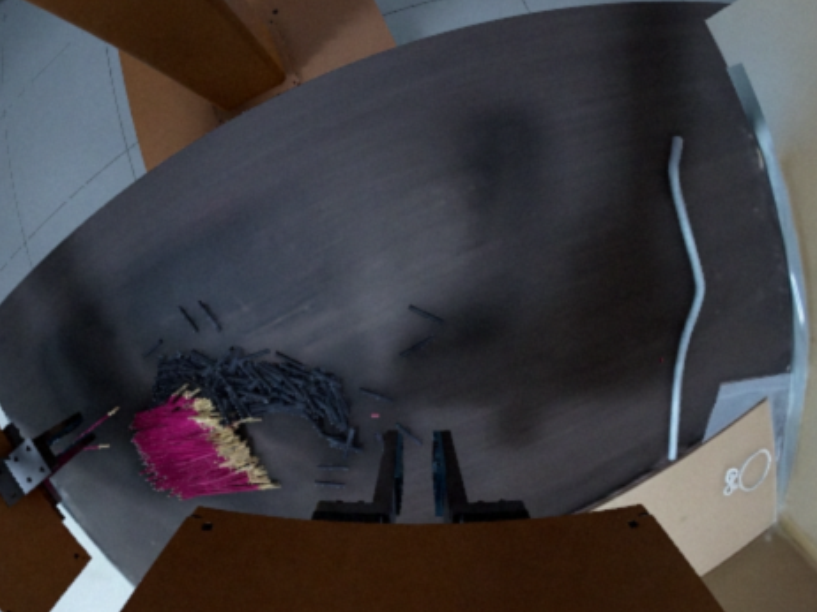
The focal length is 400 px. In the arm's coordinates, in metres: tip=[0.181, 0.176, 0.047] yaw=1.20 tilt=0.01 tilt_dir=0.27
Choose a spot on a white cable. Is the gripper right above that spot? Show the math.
White cable: pixel (697, 266)
Spot straight below the gripper: (416, 404)
Gap right in the picture ~ 0.196 m
Gap up in the picture ~ 0.100 m
Picture right, in the arm's axes = (cos(yaw), sin(yaw)) = (cos(1.20), sin(1.20)) = (0.362, 0.932)
Picture up, in the arm's axes = (-sin(yaw), cos(yaw)) = (-0.932, 0.362)
Move = gap right * picture right + gap up * picture up = 0.196 * (0.362, 0.932) + 0.100 * (-0.932, 0.362) = (-0.022, 0.219) m
New position = tip + move = (0.181, 0.176) + (-0.022, 0.219) = (0.159, 0.395) m
Length of the move = sqrt((-0.022)**2 + 0.219**2) = 0.220 m
Lined up (within 0.02 m)? 0.220 >= 0.02, so no
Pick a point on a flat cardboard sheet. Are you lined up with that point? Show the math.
Flat cardboard sheet: pixel (715, 517)
Spot straight below the gripper: (416, 404)
Gap right in the picture ~ 0.288 m
Gap up in the picture ~ -0.130 m
Picture right, in the arm's axes = (cos(yaw), sin(yaw)) = (cos(1.20), sin(1.20)) = (0.362, 0.932)
Picture up, in the arm's axes = (-sin(yaw), cos(yaw)) = (-0.932, 0.362)
Move = gap right * picture right + gap up * picture up = 0.288 * (0.362, 0.932) + (-0.130) * (-0.932, 0.362) = (0.225, 0.221) m
New position = tip + move = (0.181, 0.176) + (0.225, 0.221) = (0.406, 0.397) m
Length of the move = sqrt(0.225**2 + 0.221**2) = 0.315 m
Lined up (within 0.02 m)? 0.315 >= 0.02, so no
